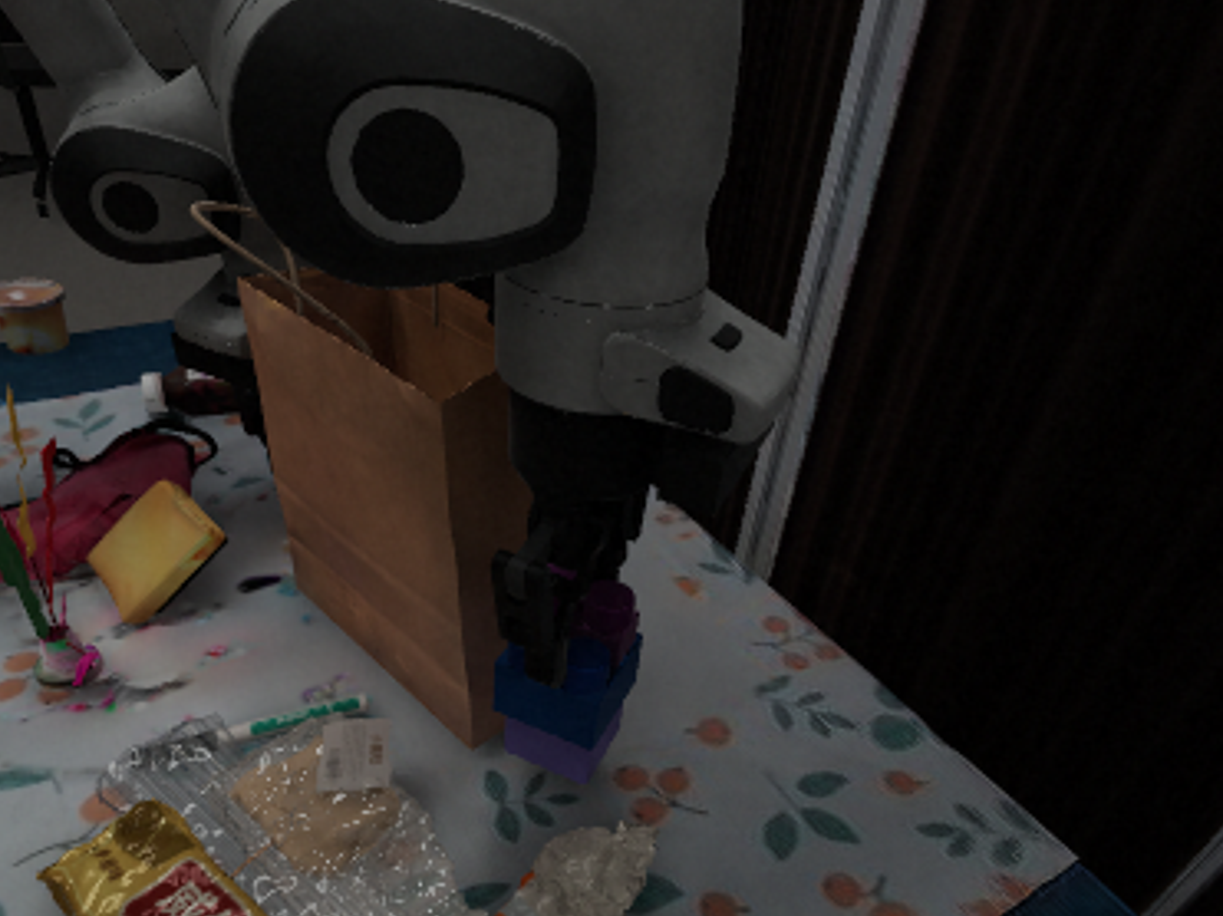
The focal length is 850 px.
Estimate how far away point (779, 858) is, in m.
0.53
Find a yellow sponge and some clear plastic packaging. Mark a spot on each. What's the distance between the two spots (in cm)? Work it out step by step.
Yellow sponge: at (166, 565), depth ≈ 61.8 cm
Clear plastic packaging: at (179, 775), depth ≈ 49.5 cm
Offset across the image ≈ 14.2 cm
Depth offset = 61.8 − 49.5 = 12.3 cm
Total distance = √(offset across the image² + depth offset²) = √(14.2² + 12.3²) = 18.8 cm
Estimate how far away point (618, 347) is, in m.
0.32
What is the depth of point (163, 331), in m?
1.01
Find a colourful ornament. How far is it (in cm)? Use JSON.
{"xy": [67, 670], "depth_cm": 57.3}
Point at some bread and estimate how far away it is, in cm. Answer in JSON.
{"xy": [318, 795], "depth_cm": 47.3}
